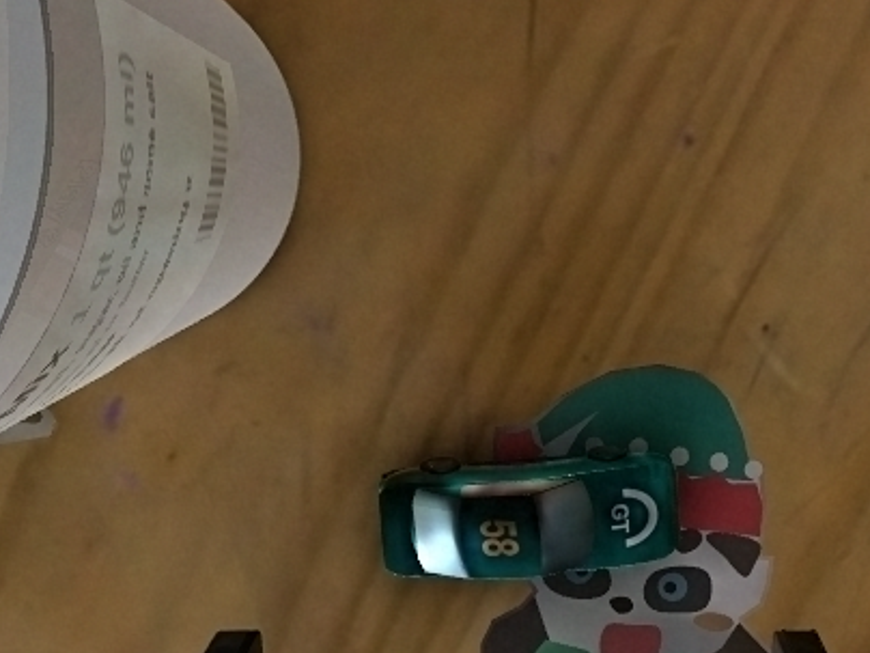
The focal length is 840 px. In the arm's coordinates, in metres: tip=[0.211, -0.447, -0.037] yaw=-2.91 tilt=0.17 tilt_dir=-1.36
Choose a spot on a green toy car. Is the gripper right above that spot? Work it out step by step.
Green toy car: pixel (541, 522)
Going straight down, the gripper lands at: (523, 557)
Error right in the picture ~ 0.004 m
Error up in the picture ~ 0.008 m
Picture right, in the arm's axes = (cos(yaw), sin(yaw)) = (cos(-2.91), sin(-2.91)) = (-0.973, -0.230)
Picture up, in the arm's axes = (-sin(yaw), cos(yaw)) = (0.230, -0.973)
Move = error right * picture right + error up * picture up = 0.004 * (-0.973, -0.230) + 0.008 * (0.230, -0.973) = (-0.002, -0.009) m
Target = tip + move = (0.211, -0.447) + (-0.002, -0.009) = (0.209, -0.456) m
Distance to move = sqrt((-0.002)**2 + (-0.009)**2) = 0.009 m
Lined up (within 0.02 m)? 0.009 < 0.02, so yes
